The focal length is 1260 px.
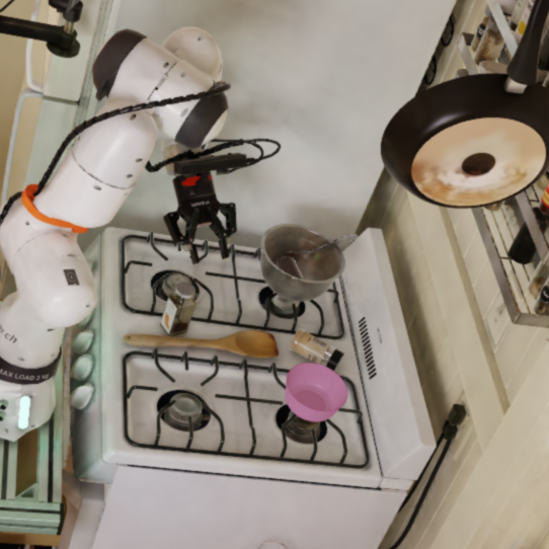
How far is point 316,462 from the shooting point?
7.510 ft

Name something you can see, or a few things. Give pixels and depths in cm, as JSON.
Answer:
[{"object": "stove grate", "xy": [128, 396], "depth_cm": 227.9}, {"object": "wooden spoon", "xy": [235, 344], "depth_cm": 243.6}, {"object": "frying pan", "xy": [444, 148], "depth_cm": 173.2}]

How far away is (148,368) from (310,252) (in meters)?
0.434

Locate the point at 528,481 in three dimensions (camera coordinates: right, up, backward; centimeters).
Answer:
(41.8, -34.1, -207.1)

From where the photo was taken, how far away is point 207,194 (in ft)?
7.828

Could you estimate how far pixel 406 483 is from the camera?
2324 mm

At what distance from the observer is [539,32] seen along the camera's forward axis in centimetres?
164.1

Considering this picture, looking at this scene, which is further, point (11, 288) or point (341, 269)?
point (11, 288)

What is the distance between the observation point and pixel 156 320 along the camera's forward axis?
244.7 cm

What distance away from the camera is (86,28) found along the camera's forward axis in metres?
2.385

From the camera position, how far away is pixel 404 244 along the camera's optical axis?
8.894ft

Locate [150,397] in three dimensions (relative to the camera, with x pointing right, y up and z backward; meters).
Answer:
(-0.229, -0.227, -2.328)

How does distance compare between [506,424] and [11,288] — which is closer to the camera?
[506,424]

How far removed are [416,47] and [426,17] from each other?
0.221 feet

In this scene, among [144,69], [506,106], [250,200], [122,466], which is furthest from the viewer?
[250,200]

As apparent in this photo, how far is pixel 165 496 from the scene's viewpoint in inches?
89.12

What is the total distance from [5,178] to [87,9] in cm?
44.9

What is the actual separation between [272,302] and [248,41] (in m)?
0.536
